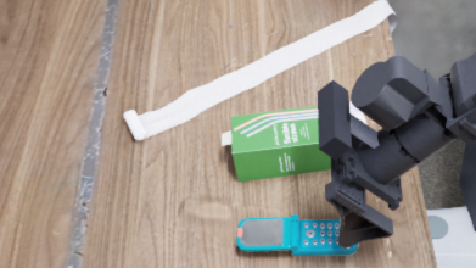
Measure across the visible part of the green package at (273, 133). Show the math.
True size ≈ 9.4 cm
Opposite edges: (270, 110), (279, 176)
Size in pixels = sqrt((279 - 270)^2 + (176 - 110)^2) = 67 px
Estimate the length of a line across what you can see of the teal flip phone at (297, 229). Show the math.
True size ≈ 5.3 cm
Opposite edges: (297, 215), (297, 255)
Size in pixels = 255 - 215 = 40 px
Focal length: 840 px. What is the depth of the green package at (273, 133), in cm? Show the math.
Depth = focal length * true size / size in pixels = 840 * 9.4 / 67 = 117.9 cm
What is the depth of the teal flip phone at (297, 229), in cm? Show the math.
Depth = focal length * true size / size in pixels = 840 * 5.3 / 40 = 111.3 cm
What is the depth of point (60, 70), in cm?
133.9
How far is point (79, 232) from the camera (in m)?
1.104
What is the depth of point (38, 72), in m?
1.335
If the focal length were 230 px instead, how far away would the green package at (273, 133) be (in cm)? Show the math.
Depth = focal length * true size / size in pixels = 230 * 9.4 / 67 = 32.3 cm
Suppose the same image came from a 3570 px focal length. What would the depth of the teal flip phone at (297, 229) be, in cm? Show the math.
Depth = focal length * true size / size in pixels = 3570 * 5.3 / 40 = 473.0 cm
